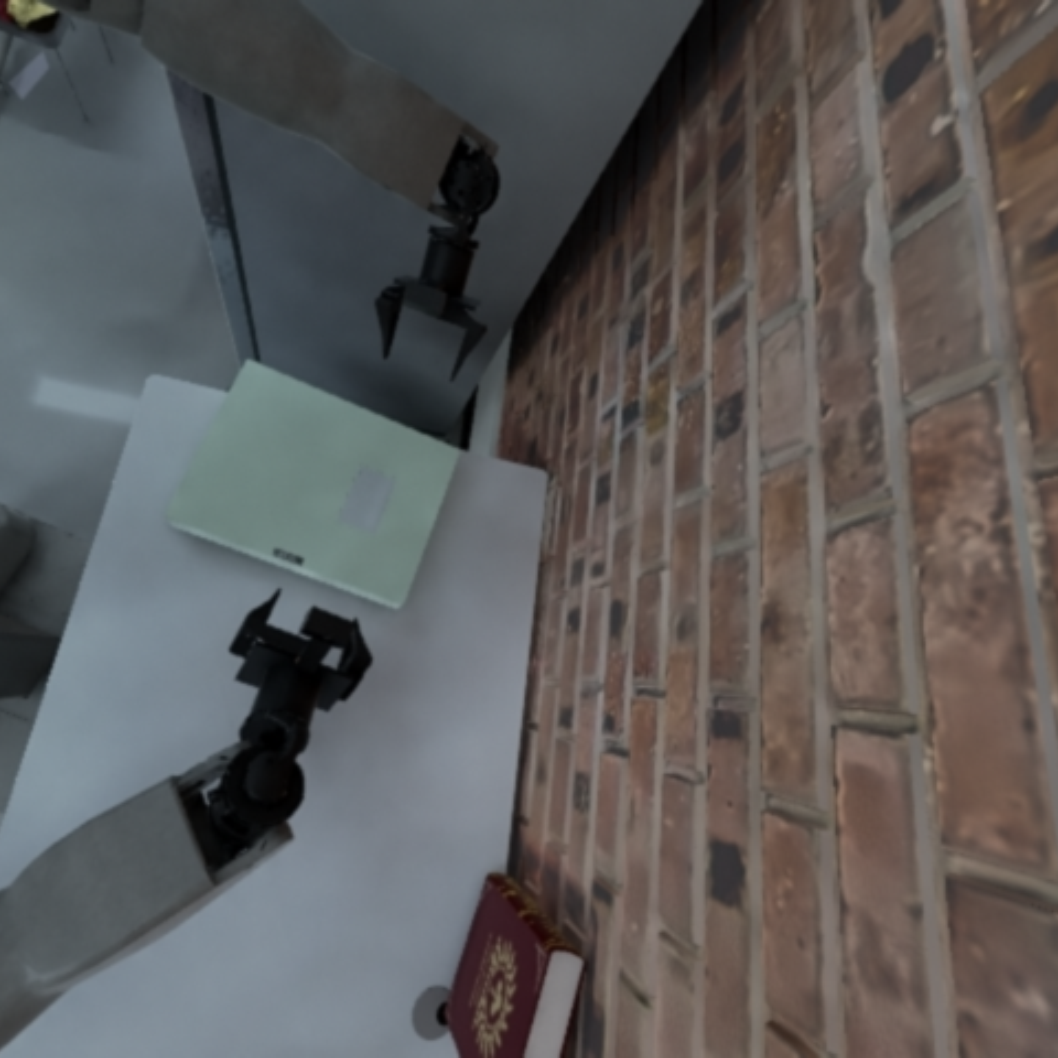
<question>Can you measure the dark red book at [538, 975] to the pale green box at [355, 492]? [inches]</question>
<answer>approx. 22.4 inches</answer>
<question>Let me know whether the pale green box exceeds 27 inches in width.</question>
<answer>nope</answer>
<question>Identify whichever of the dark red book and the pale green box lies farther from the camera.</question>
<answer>the pale green box</answer>
